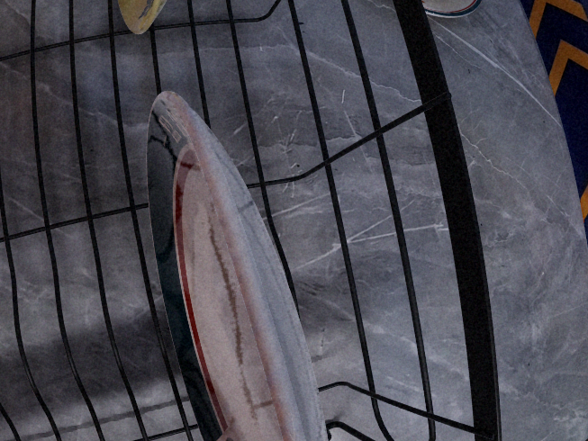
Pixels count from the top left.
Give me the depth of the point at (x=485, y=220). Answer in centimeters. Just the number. 35.0
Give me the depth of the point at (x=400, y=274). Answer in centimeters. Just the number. 31.2
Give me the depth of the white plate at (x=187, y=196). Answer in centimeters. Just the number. 16.9
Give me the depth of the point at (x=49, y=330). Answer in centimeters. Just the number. 22.8
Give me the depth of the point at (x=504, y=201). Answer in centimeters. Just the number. 36.1
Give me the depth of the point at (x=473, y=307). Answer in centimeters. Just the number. 14.9
